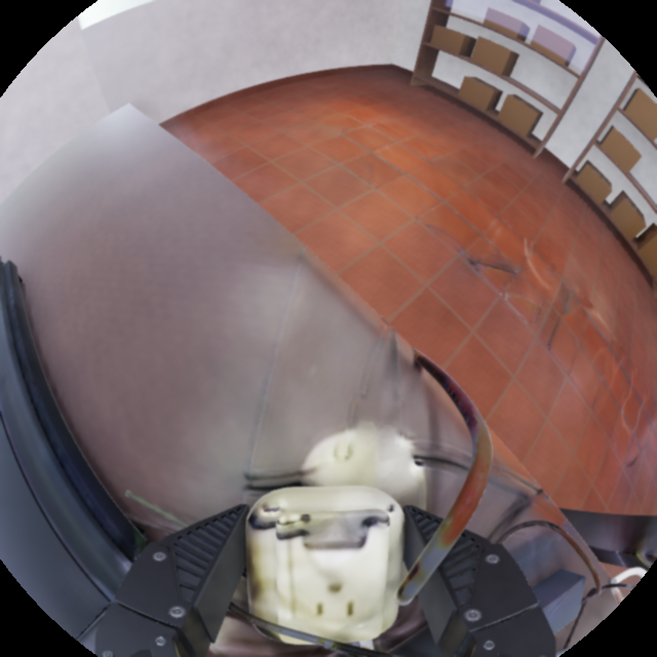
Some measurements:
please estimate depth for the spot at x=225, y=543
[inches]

Somewhere near 3.0 in.

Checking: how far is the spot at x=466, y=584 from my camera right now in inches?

Depth: 2.0 in.

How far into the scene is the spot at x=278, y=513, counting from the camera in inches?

Around 3.7 in.

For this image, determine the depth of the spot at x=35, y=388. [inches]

I'd say 4.1 in.

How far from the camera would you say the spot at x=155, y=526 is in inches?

Approximately 4.2 in.

